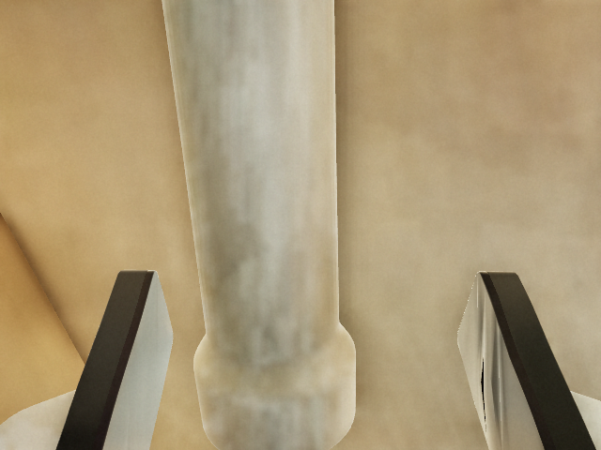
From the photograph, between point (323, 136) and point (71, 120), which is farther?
point (71, 120)

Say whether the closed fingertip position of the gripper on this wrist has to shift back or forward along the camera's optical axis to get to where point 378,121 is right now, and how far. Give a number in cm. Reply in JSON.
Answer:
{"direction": "forward", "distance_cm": 2.4}

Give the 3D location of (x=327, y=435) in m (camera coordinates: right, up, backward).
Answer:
(0.006, -0.048, -0.120)

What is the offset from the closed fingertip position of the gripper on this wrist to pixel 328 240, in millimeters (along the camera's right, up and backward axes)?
(2, 9, -6)

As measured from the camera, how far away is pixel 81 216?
148 mm

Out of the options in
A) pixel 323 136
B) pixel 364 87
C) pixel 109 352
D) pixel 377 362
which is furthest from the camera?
pixel 377 362

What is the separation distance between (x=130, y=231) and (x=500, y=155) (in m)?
0.10

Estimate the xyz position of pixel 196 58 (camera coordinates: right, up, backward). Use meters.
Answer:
(-0.019, 0.031, -0.097)

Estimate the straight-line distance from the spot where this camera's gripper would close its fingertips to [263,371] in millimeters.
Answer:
24

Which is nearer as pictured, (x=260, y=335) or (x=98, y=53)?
(x=260, y=335)

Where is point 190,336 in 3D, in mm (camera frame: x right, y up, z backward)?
(-33, -33, -157)

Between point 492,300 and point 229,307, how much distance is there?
0.174 feet

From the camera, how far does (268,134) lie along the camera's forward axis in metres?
0.10

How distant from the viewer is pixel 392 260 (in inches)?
5.61

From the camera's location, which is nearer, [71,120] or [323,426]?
[323,426]

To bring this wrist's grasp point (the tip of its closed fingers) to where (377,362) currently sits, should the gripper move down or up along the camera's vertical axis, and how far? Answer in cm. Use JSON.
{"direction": "down", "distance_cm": 2.8}

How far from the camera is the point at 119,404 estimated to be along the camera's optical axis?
0.08 meters

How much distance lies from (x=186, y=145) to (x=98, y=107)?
46mm

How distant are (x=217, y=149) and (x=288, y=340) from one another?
44 millimetres

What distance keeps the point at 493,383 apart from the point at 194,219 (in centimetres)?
6.6

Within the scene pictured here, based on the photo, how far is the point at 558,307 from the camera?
14.2 cm

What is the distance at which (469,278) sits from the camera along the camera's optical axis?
142 millimetres

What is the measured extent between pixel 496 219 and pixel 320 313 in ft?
0.18

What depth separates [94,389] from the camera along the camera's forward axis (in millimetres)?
77

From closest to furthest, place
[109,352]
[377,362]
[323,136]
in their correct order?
[109,352], [323,136], [377,362]

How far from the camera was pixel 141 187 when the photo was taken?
0.14 meters

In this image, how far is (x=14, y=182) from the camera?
0.483 ft
